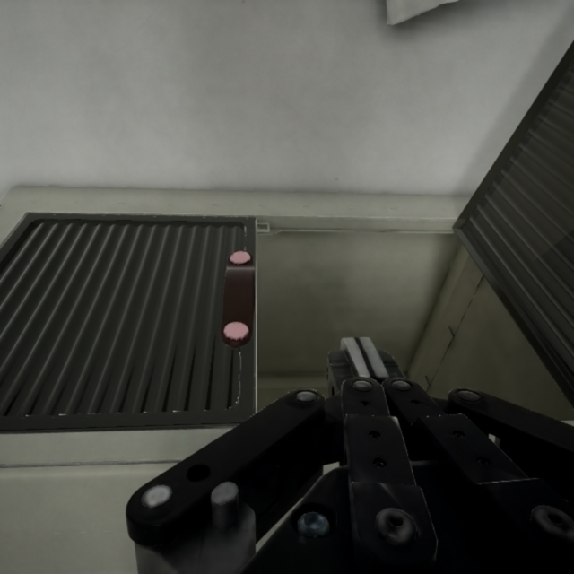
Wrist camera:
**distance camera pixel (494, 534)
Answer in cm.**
approximately 7.0 centimetres

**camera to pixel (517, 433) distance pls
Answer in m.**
approximately 0.100 metres

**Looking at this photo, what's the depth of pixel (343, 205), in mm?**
approximately 378 millimetres

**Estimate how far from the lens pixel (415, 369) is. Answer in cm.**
approximately 56.1 centimetres

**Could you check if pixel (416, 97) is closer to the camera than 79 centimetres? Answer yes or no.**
yes

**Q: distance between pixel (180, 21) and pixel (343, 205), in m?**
approximately 0.197 metres

